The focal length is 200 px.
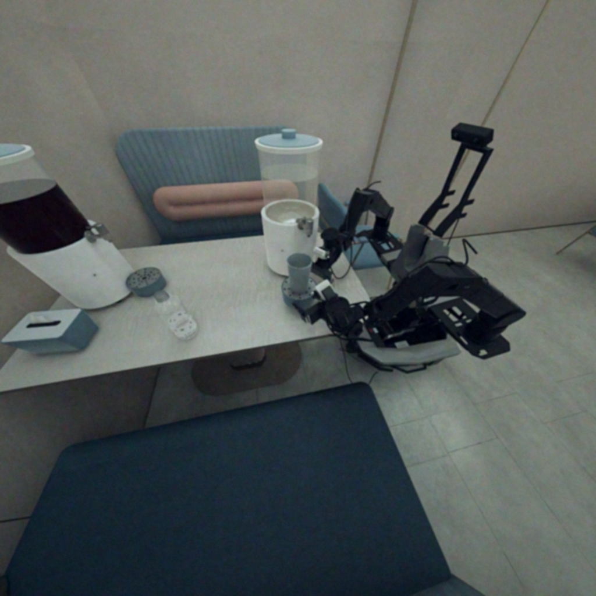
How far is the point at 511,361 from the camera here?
4.458 feet

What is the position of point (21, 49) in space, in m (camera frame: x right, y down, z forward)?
(-1.038, -0.933, 0.739)

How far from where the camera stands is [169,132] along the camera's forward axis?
115.1 centimetres

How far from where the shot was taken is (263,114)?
1261 millimetres

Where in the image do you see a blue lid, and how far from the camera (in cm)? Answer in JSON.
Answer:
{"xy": [16, 152], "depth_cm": 44.5}

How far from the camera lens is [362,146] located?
4.918 feet

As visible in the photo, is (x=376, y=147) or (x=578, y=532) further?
(x=376, y=147)

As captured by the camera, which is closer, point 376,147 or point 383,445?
point 383,445

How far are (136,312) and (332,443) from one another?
83.7cm

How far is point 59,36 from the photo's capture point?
91.2 centimetres

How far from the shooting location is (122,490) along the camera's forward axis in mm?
616

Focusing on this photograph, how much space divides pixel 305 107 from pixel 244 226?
88.8cm

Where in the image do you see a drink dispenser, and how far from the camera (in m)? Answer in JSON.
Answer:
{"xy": [46, 240], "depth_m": 0.523}

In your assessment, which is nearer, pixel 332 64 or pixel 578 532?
pixel 578 532

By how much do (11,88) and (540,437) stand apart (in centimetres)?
278.9

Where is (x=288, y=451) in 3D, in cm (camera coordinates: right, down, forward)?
(-3.3, 53.4, 68.6)

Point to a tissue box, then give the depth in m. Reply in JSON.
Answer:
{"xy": [88, 329], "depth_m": 0.613}

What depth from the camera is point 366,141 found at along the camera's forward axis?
148.1 centimetres

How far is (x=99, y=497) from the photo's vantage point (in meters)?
0.606

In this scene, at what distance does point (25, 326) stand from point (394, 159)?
224.0cm

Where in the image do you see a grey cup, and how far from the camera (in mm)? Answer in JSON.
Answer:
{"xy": [295, 266], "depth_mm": 626}
